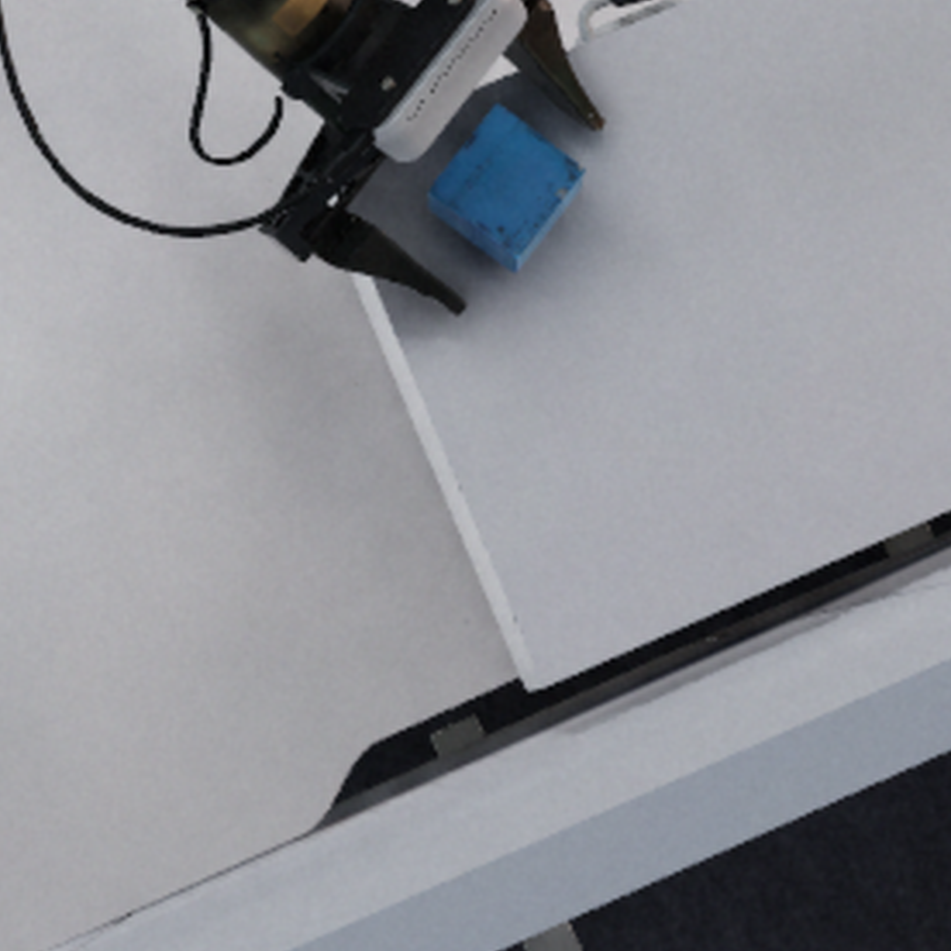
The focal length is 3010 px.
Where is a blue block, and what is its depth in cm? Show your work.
Pixel: (491, 174)
Edge pixels: (469, 237), (543, 137)
Size in the image = sqrt((543 - 469)**2 + (237 - 137)**2) = 124 px
Actual size ~ 5.6 cm
Distance = focal length * actual size / size in the image = 3010 * 5.6 / 124 = 135.9 cm
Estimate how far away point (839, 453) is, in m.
1.35
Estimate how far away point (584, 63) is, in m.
1.38
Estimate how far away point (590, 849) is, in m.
0.65
